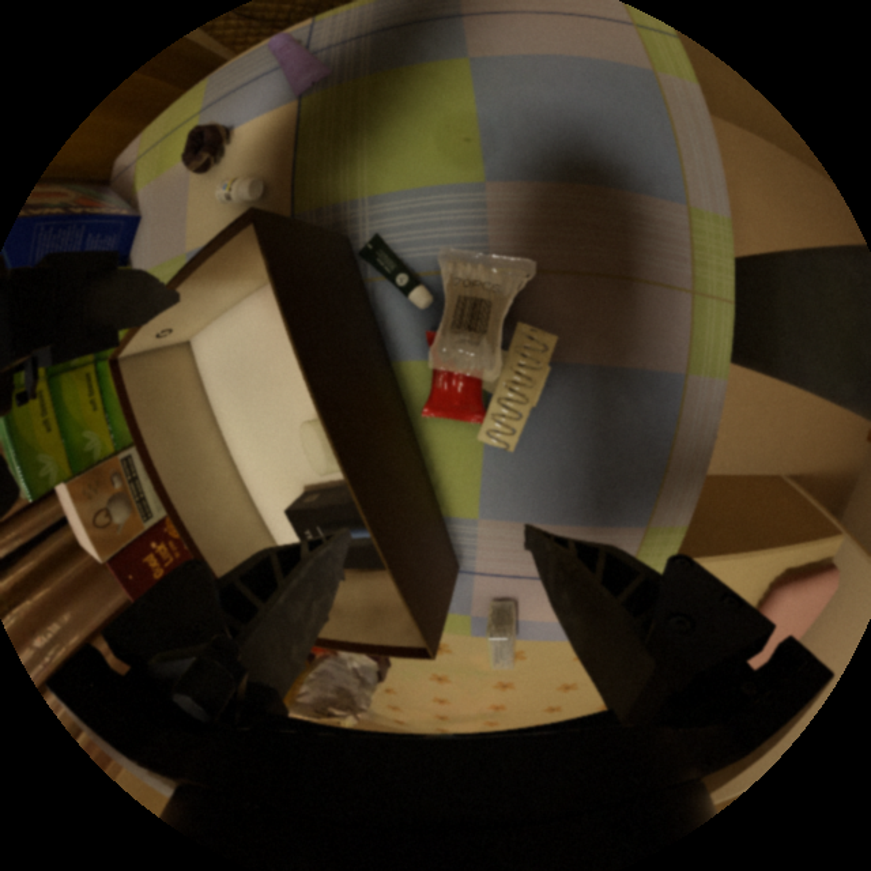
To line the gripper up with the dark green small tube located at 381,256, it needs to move 4.2 cm left.
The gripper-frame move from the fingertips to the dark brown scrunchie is 25.9 cm left, 32.6 cm up and 12.0 cm forward.
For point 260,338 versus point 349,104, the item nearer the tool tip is point 260,338.
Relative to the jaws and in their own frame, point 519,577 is 9.1 cm right, 13.9 cm down and 17.9 cm forward.
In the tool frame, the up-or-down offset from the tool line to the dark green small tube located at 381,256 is 16.5 cm up.
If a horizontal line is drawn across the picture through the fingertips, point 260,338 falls above it.
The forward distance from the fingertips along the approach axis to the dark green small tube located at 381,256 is 13.5 cm.
